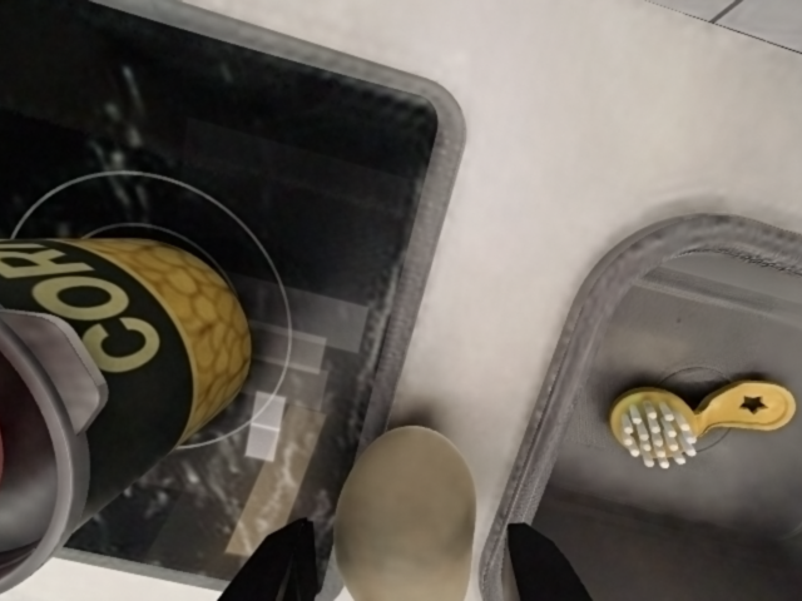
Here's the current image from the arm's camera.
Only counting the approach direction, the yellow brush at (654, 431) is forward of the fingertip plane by 6.9cm.
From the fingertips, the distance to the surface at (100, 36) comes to 16.6cm.
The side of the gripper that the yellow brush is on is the right.
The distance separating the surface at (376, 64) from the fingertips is 13.7cm.
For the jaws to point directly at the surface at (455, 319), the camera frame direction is up.
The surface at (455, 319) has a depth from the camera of 10.9cm.
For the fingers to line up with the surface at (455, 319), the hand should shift 1.4cm to the right.
